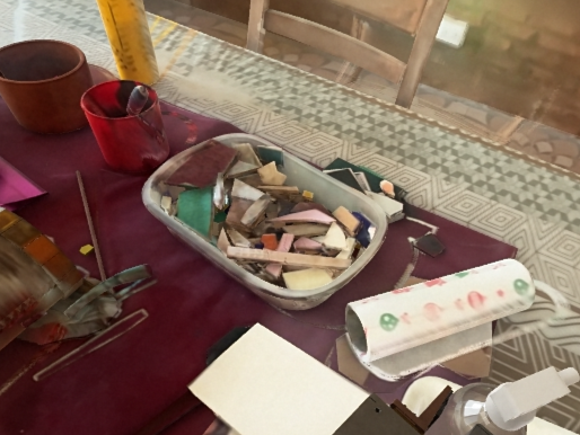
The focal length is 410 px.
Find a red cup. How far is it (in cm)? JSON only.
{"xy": [116, 138], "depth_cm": 54.1}
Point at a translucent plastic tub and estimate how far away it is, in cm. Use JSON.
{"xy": [326, 188], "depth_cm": 55.4}
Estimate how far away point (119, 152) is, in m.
0.560
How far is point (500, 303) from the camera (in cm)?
46.1
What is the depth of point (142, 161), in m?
0.580
